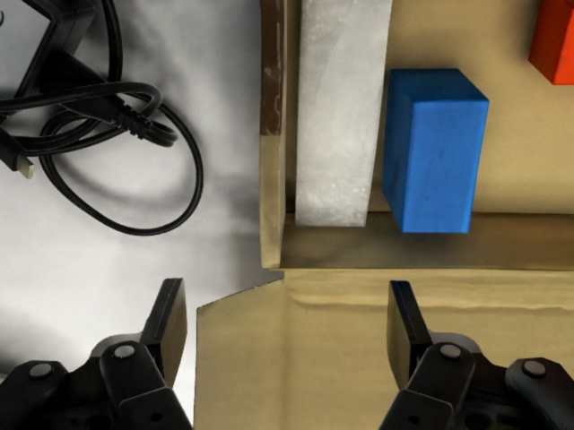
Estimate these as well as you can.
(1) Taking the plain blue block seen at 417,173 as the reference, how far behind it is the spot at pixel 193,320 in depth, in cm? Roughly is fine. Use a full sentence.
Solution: Relative to the camera, the spot at pixel 193,320 is deeper than the plain blue block seen at 417,173 by 9 centimetres.
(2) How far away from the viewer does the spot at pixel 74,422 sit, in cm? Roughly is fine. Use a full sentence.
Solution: The spot at pixel 74,422 has a depth from the camera of 13 centimetres.
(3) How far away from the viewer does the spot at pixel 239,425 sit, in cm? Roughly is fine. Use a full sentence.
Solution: In camera coordinates, the spot at pixel 239,425 has a depth of 24 centimetres.
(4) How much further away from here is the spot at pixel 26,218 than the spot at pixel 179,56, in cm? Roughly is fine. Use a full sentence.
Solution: The spot at pixel 26,218 is more remote from the camera than the spot at pixel 179,56 by 4 centimetres.
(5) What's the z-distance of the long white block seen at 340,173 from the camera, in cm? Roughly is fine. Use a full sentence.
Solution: The camera depth at the long white block seen at 340,173 is 25 centimetres.
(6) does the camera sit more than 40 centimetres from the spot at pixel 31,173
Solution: No.
